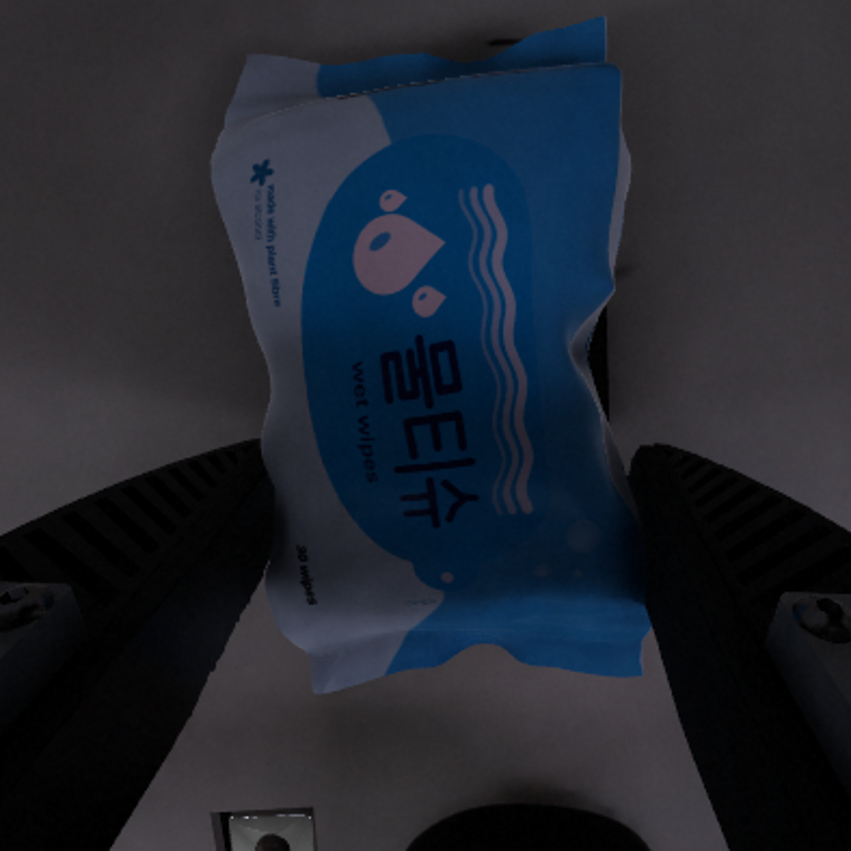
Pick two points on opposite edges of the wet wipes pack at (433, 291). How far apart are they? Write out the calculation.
Physical span: about 12.8 cm
Edges: (409, 54), (471, 645)
Span in the image = sqrt((471 - 409)^2 + (645 - 54)^2) = 594 px
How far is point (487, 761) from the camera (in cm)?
18.3
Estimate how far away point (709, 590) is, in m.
0.08
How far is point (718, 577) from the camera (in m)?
0.08
